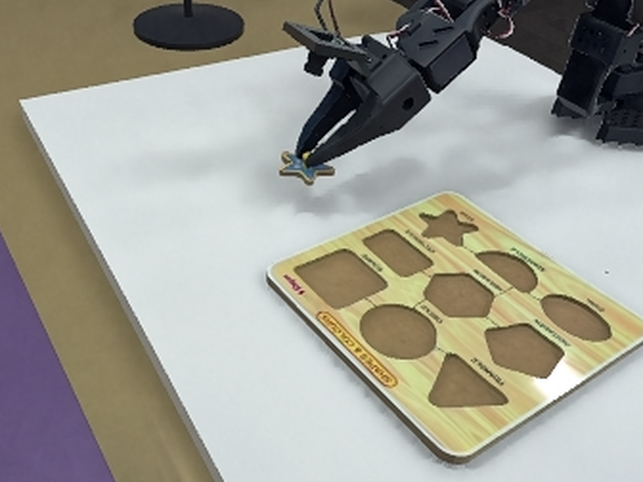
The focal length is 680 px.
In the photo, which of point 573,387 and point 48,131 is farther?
point 48,131

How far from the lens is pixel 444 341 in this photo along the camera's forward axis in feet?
1.41

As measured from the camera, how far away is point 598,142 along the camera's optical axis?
67.2cm

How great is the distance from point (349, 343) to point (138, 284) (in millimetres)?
150

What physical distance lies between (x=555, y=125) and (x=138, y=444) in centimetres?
51.0

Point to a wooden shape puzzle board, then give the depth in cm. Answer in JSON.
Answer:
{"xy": [444, 282], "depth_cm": 48.0}

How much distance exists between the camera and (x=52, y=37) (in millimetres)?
820

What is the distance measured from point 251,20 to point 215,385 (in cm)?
63.0

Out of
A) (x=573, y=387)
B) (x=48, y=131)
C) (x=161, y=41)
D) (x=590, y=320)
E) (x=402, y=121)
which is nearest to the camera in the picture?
(x=573, y=387)

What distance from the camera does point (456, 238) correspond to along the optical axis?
520 mm

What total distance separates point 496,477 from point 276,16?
2.336 feet

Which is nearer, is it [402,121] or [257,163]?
[402,121]

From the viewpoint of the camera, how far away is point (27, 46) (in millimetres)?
794

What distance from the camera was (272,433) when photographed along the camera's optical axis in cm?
37.4

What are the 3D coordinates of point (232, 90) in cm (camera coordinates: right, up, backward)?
(-9.1, 15.3, -69.4)

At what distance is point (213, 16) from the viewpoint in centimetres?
86.6

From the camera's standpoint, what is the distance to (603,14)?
0.61 m

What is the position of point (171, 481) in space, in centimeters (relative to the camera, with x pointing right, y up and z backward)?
(-8.3, -13.2, -36.4)
